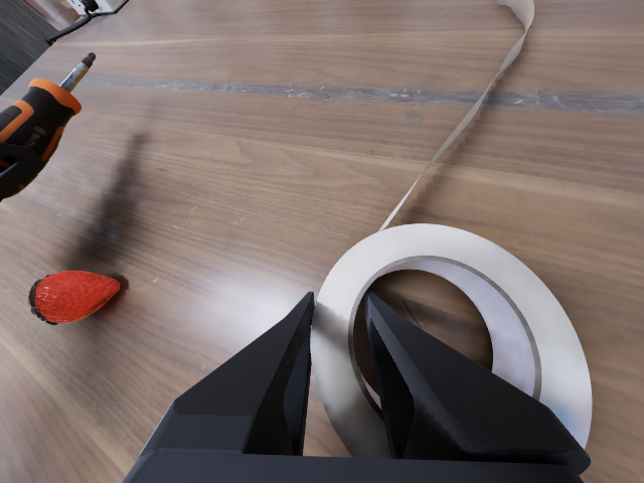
Quick check: how far is the red strawberry located at <81, 296> from the point at <297, 344>, in m?
Answer:
0.210 m
Range to the point at <165, 229>, in m?
Answer:
0.203 m
For this image, determine the depth of the red strawberry located at <81, 296>. (in m)
Answer:
0.163 m
Let me know the depth of the point at <325, 136>. (in m)
Answer:
0.199 m
